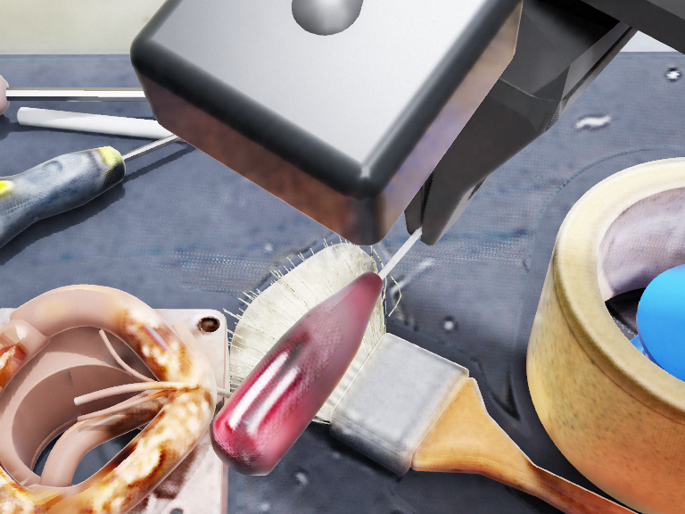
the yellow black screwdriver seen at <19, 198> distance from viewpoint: 0.386 m
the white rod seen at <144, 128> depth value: 0.430 m
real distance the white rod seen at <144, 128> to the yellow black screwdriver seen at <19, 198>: 0.062 m
